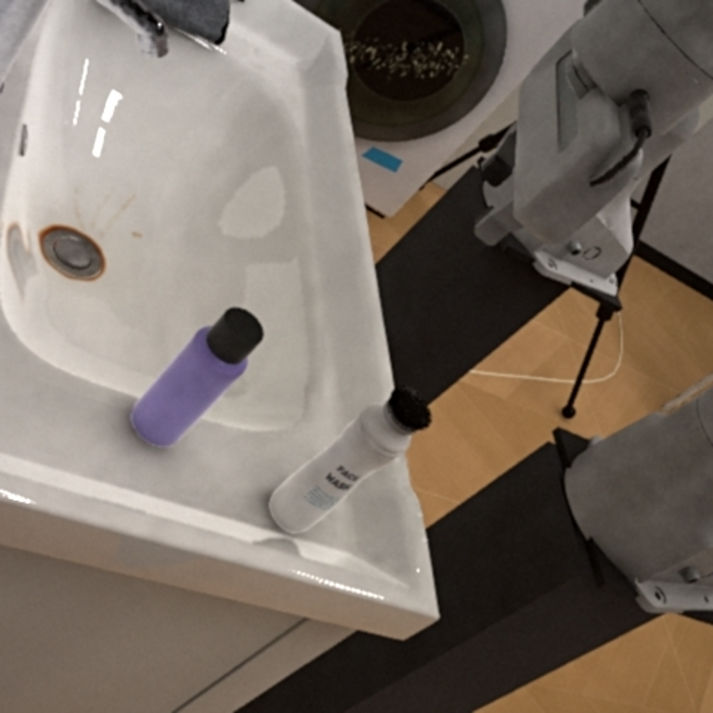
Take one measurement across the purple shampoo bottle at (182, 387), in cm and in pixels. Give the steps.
Actual span ~ 4.0 cm
Edges: (163, 370), (207, 410)
Span in the image = sqrt((207 - 163)**2 + (410 - 370)**2) = 59 px
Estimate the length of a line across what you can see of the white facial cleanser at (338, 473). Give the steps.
Actual span ~ 3.4 cm
Edges: (320, 453), (353, 489)
Span in the image = sqrt((353 - 320)**2 + (489 - 453)**2) = 49 px
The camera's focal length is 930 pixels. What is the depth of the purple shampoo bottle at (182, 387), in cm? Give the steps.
Distance from the camera = focal length * actual span / span in the image = 930 * 4.0 / 59 = 63.1 cm
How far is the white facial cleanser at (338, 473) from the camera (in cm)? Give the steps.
Distance from the camera = focal length * actual span / span in the image = 930 * 3.4 / 49 = 64.5 cm
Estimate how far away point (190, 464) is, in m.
0.665
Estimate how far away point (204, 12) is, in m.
1.021
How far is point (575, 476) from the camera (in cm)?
87.1
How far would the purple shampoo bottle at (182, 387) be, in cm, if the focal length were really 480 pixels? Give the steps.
Distance from the camera = focal length * actual span / span in the image = 480 * 4.0 / 59 = 32.5 cm
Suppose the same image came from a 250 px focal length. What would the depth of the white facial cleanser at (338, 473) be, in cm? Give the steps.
Distance from the camera = focal length * actual span / span in the image = 250 * 3.4 / 49 = 17.3 cm
